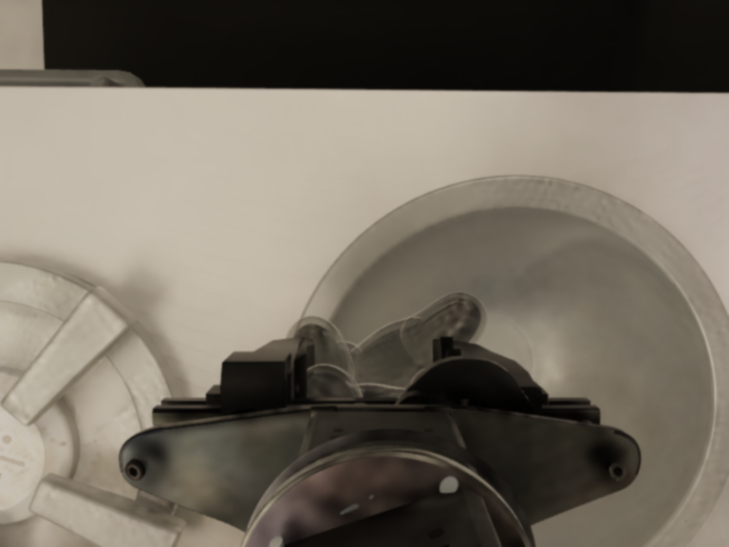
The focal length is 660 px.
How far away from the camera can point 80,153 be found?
226 mm

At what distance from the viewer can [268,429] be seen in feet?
0.42

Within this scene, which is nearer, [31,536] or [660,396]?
[31,536]

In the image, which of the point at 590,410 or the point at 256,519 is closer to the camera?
the point at 256,519

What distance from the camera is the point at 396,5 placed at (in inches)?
27.63

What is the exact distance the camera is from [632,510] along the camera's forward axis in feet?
0.83

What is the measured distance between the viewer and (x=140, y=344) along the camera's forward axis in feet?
0.73

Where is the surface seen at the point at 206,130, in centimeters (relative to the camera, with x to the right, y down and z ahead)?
(-5.4, -4.9, 22.5)

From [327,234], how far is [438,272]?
0.213 ft

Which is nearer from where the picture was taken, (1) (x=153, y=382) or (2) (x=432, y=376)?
(2) (x=432, y=376)

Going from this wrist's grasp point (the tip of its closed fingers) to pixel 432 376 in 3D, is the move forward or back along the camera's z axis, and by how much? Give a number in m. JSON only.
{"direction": "back", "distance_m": 0.058}

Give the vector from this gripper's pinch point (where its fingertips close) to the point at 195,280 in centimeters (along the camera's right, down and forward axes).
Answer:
(-6.2, -2.7, 3.6)

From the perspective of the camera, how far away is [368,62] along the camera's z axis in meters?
0.71

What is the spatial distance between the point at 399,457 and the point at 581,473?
0.06 m

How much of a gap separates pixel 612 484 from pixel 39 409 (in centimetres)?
17.1

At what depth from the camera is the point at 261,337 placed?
0.23m

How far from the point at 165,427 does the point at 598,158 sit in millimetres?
169

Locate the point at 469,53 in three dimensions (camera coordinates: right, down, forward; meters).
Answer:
(0.112, -0.234, 0.707)

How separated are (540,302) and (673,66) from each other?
548 millimetres

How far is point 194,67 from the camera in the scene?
2.320 feet

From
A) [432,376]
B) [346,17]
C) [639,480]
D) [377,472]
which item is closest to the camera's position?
[377,472]

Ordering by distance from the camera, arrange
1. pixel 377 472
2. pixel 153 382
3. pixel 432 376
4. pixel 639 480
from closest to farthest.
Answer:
pixel 377 472
pixel 432 376
pixel 153 382
pixel 639 480

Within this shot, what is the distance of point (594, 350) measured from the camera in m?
0.28

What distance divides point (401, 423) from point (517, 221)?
0.15 meters

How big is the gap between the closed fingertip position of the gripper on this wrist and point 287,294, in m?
0.05

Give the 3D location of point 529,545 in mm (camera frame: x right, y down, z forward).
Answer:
(21, 34, 84)

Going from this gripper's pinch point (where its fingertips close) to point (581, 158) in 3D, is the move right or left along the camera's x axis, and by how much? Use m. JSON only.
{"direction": "right", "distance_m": 0.071}
